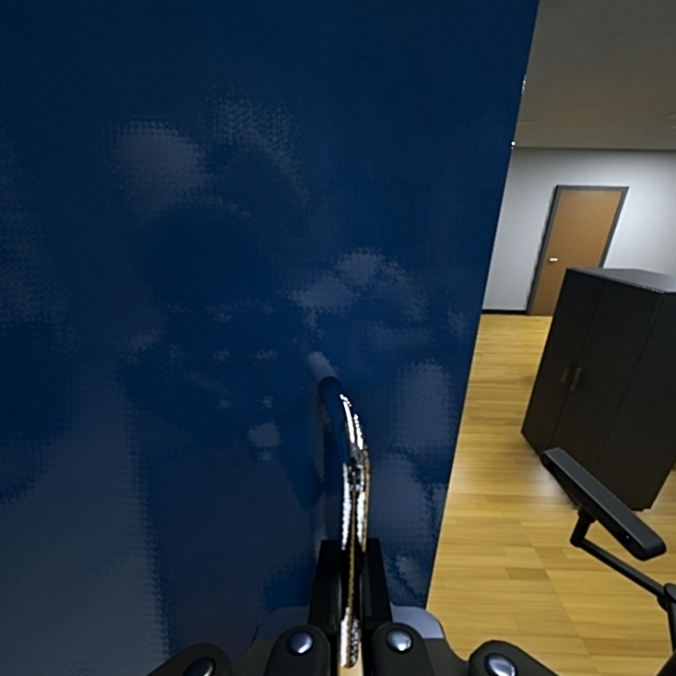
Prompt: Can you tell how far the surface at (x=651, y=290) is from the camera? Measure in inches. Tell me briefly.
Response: The camera sees the surface at (x=651, y=290) at a depth of 55.1in.

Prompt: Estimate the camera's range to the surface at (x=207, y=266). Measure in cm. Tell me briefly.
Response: In camera coordinates, the surface at (x=207, y=266) has a depth of 7.8cm.

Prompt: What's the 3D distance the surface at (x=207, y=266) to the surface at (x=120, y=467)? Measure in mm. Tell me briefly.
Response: Straight-line distance, the surface at (x=207, y=266) to the surface at (x=120, y=467): 62mm.

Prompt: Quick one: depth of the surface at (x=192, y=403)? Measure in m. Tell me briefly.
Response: Looking through the camera, the surface at (x=192, y=403) is about 0.089m away.

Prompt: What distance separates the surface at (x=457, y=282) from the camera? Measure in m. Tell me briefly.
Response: Along the camera's viewing axis, the surface at (x=457, y=282) is 0.097m out.

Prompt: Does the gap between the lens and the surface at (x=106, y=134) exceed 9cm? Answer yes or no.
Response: no

